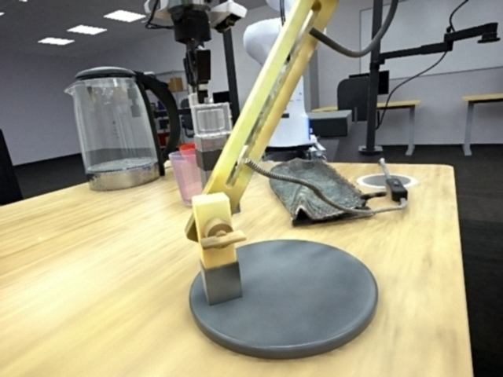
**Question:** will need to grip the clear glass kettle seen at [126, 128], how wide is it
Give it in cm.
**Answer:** 21.6 cm.

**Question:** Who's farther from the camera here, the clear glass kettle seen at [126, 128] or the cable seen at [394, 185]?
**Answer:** The clear glass kettle.

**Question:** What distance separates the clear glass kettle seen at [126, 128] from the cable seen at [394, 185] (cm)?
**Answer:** 51.1 cm.

